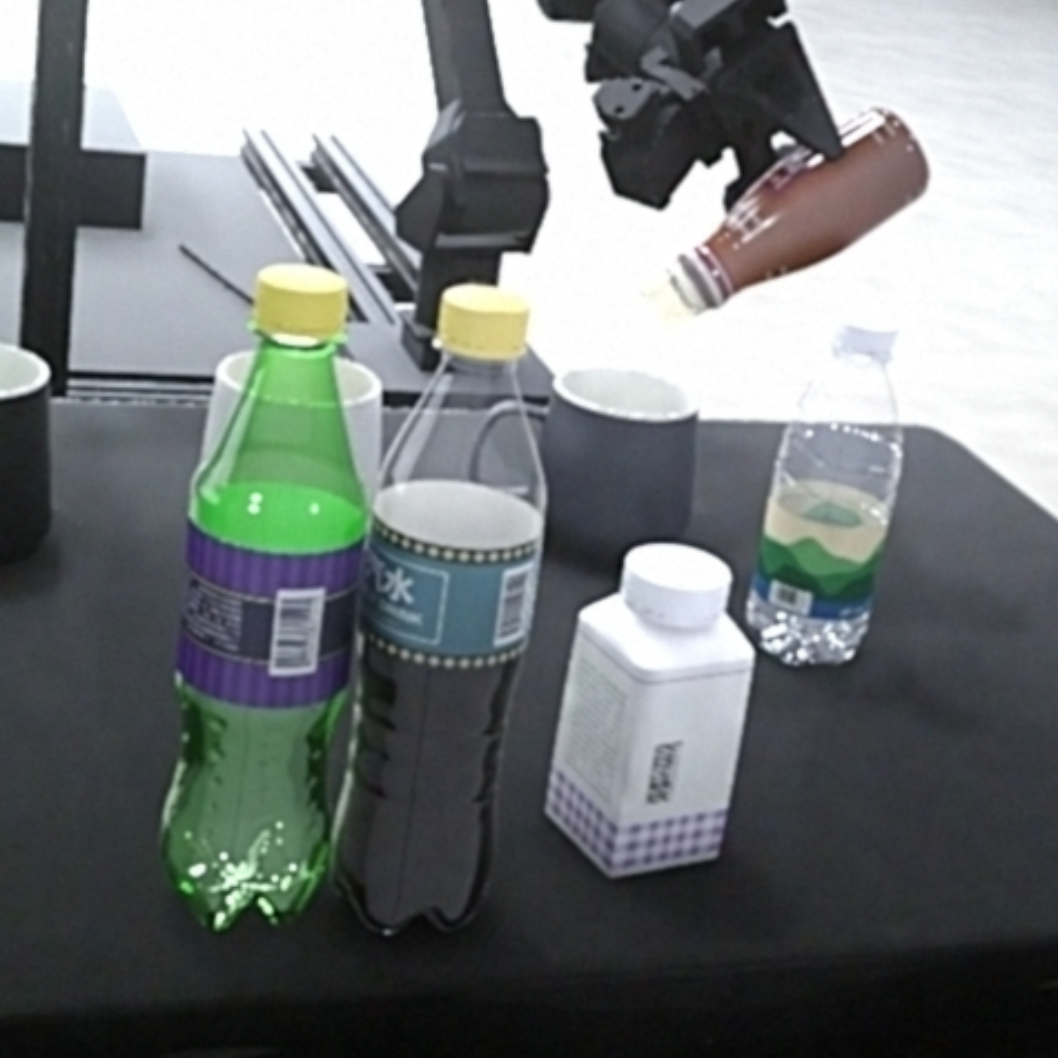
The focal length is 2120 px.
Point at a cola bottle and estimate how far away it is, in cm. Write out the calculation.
Position in the image: (424, 667)
Edges: (399, 928), (490, 287)
Span in pixels = √((490 − 399)² + (928 − 287)²) = 647 px
Physical span ≈ 24.1 cm
Distance from the camera = focal length × physical span ÷ span in pixels = 2120 × 24.1 ÷ 647 = 79.0 cm
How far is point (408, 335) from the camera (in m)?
1.478
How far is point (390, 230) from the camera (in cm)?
186.6
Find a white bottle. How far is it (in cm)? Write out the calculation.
Position in the image: (644, 727)
Edges: (623, 875), (683, 548)
Span in pixels = √((683 − 623)² + (875 − 548)²) = 332 px
Physical span ≈ 13.4 cm
Distance from the camera = focal length × physical span ÷ span in pixels = 2120 × 13.4 ÷ 332 = 85.6 cm
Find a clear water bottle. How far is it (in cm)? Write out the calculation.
Position in the image: (829, 446)
Edges: (798, 663), (868, 312)
Span in pixels = √((868 − 798)² + (663 − 312)²) = 358 px
Physical span ≈ 17.9 cm
Distance from the camera = focal length × physical span ÷ span in pixels = 2120 × 17.9 ÷ 358 = 106.0 cm
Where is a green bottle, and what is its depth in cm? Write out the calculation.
Position in the image: (252, 584)
Edges: (238, 913), (303, 267)
Span in pixels = √((303 − 238)² + (913 − 267)²) = 649 px
Physical span ≈ 23.6 cm
Distance from the camera = focal length × physical span ÷ span in pixels = 2120 × 23.6 ÷ 649 = 77.1 cm
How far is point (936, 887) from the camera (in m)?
0.889
